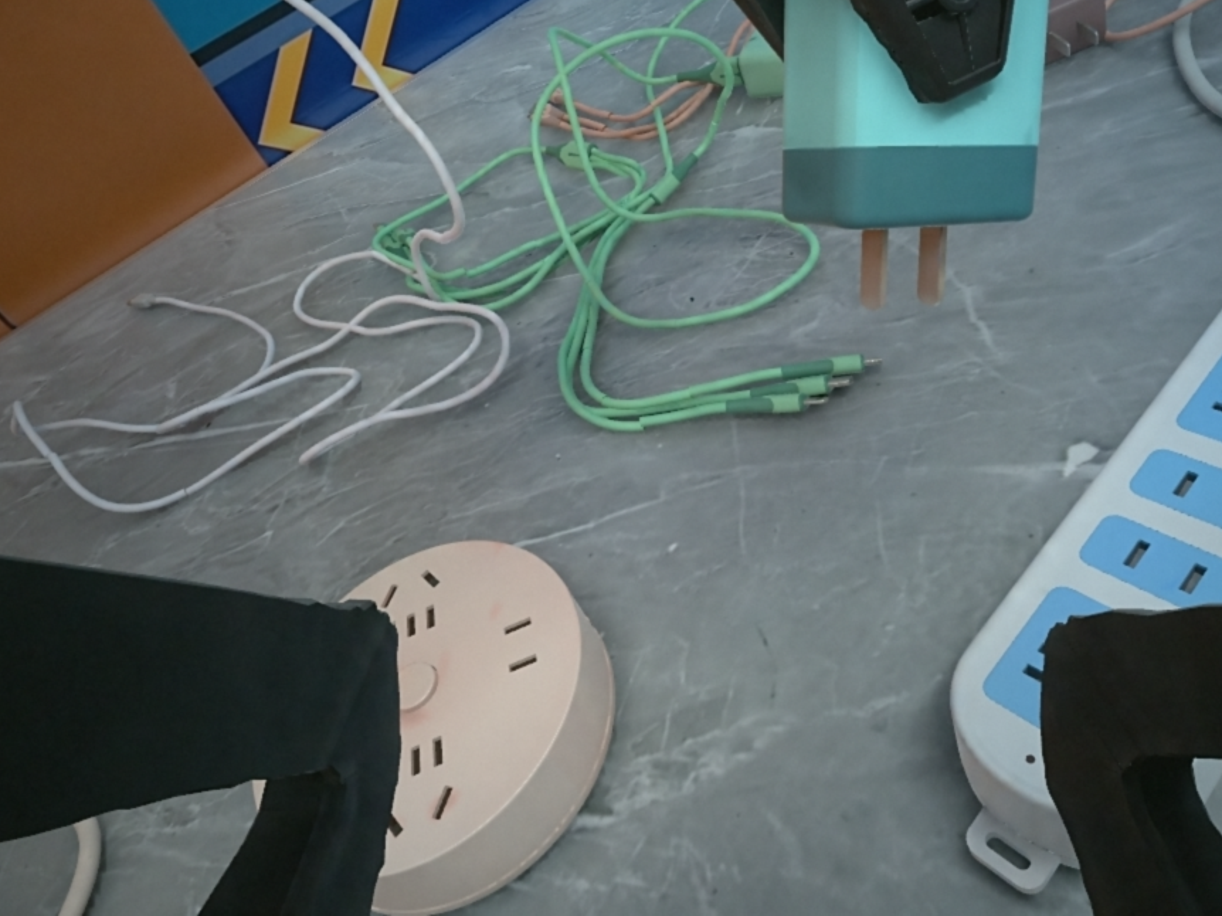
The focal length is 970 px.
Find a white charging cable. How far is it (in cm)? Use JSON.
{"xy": [383, 92], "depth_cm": 31.8}
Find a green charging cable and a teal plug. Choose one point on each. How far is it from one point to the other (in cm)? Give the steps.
Green charging cable: pixel (488, 292), depth ~ 45.2 cm
Teal plug: pixel (830, 129), depth ~ 15.9 cm
Gap across the image ~ 10.6 cm
Depth gap = 45.2 - 15.9 = 29.3 cm
Distance = sqrt(gap across the image**2 + depth gap**2) = sqrt(10.6**2 + 29.3**2) = 31.2 cm
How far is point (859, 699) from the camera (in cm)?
25.7
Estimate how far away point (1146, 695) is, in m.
0.069
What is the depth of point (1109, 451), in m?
0.286
